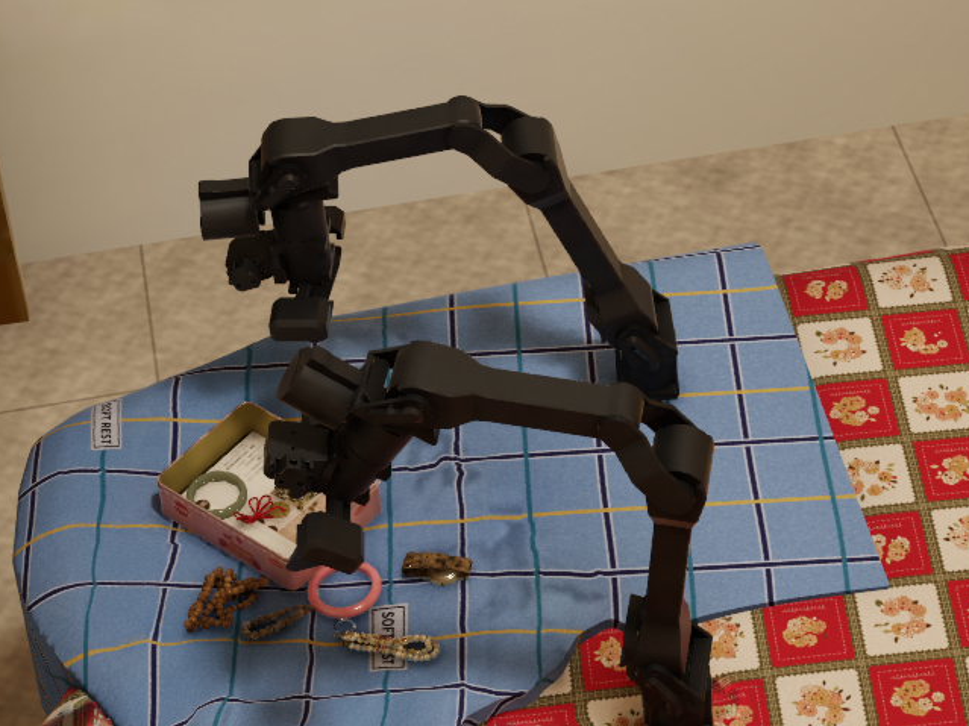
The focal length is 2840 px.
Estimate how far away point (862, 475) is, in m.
3.09
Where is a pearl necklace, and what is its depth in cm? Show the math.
Pixel: (384, 641)
Endpoints: (346, 644), (439, 649)
Apparent size = sqrt((439 - 346)^2 + (649 - 644)^2) = 93 px
Physical size: about 9.9 cm
Depth = focal length * physical size / apparent size = 2840 * 9.9 / 93 = 302.3 cm
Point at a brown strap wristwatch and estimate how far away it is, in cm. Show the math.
Pixel: (435, 566)
Endpoints: (403, 562), (469, 574)
Apparent size = sqrt((469 - 403)^2 + (574 - 562)^2) = 67 px
Physical size: about 7.2 cm
Depth = focal length * physical size / apparent size = 2840 * 7.2 / 67 = 305.2 cm
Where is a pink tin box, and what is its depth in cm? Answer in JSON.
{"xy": [187, 466], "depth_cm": 312.6}
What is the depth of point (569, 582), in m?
2.99
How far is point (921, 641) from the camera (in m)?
2.91
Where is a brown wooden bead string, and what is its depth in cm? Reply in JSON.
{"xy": [220, 599], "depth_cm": 298.5}
